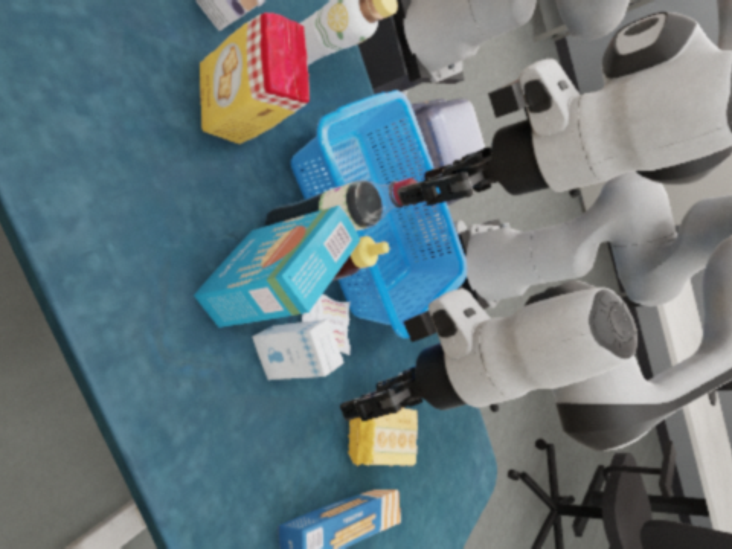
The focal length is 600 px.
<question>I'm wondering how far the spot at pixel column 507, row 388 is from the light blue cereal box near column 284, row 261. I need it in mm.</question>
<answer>276</answer>
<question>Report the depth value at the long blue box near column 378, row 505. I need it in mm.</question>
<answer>891</answer>
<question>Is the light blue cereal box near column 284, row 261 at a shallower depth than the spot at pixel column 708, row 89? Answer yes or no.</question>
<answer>no</answer>
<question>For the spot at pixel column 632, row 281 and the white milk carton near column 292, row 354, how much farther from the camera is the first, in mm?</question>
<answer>324</answer>
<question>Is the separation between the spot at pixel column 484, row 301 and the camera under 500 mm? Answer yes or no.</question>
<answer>no</answer>
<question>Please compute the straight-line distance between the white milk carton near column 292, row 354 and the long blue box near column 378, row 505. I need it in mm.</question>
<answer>289</answer>
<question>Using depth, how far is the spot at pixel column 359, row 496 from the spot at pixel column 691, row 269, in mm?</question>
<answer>667</answer>
